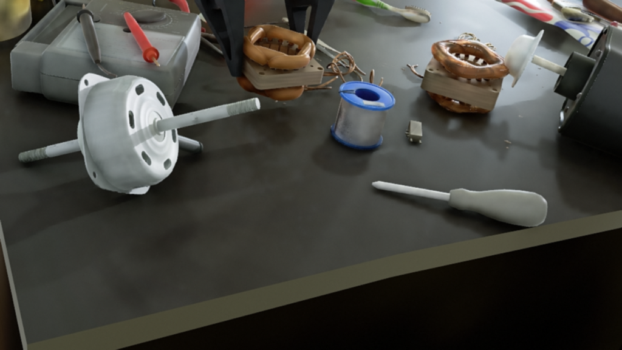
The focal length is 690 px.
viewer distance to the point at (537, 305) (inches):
26.7
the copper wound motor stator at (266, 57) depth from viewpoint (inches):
22.8
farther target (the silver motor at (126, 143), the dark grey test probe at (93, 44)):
dark grey test probe
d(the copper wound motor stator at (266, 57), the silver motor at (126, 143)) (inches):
7.5
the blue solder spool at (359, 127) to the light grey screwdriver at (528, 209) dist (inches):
6.0
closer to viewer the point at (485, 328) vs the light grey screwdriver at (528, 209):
light grey screwdriver at (528, 209)
